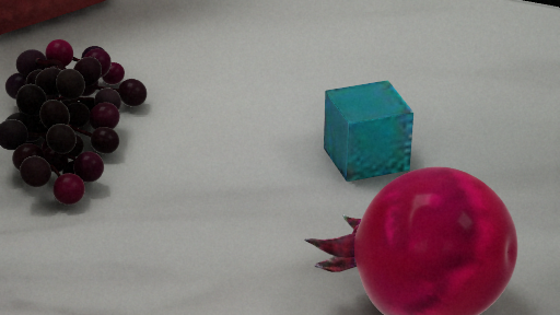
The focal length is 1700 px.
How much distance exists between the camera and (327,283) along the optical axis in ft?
2.995

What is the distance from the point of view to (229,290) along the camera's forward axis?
90.7 centimetres

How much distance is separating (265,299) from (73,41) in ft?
1.045

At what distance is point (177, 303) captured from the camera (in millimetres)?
897

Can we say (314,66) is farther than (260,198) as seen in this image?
Yes

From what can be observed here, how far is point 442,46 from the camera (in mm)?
1144

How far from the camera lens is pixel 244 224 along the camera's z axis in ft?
3.151

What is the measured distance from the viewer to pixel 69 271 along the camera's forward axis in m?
0.921

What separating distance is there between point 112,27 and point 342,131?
0.792 feet

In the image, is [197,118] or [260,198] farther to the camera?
[197,118]

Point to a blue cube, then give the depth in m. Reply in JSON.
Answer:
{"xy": [362, 129], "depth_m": 0.983}

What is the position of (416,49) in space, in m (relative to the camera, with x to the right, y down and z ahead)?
(0.091, -0.072, 1.140)

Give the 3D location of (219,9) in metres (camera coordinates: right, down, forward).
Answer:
(-0.042, -0.103, 1.189)

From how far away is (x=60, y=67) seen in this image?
103.4 centimetres

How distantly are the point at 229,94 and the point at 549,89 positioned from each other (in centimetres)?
20.6

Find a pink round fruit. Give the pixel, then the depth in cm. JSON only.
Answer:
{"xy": [446, 218], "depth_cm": 83.7}

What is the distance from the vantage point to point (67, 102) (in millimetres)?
1047

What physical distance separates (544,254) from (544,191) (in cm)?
6.4

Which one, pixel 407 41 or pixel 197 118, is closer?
pixel 197 118
